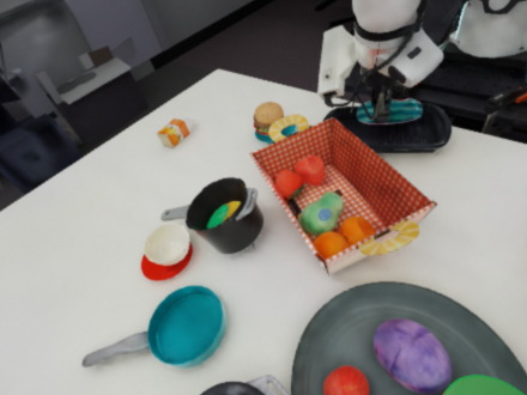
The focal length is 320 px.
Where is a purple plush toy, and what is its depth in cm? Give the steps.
Pixel: (417, 365)
Endpoints: (391, 377), (433, 335)
Span in the image = √((433 − 391)² + (377 − 335)²) = 59 px
True span ≈ 6.5 cm
Depth = focal length × true span ÷ span in the image = 320 × 6.5 ÷ 59 = 35.3 cm
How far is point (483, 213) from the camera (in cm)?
51.4
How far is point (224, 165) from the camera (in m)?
0.730
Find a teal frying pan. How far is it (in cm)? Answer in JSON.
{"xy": [180, 345], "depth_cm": 46.3}
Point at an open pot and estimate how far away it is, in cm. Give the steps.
Pixel: (240, 235)
Endpoints: (202, 239), (236, 178)
Span in the image = √((236 − 202)² + (239 − 178)²) = 70 px
True span ≈ 11.9 cm
Depth = focal length × true span ÷ span in the image = 320 × 11.9 ÷ 70 = 54.4 cm
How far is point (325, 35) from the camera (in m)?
0.558
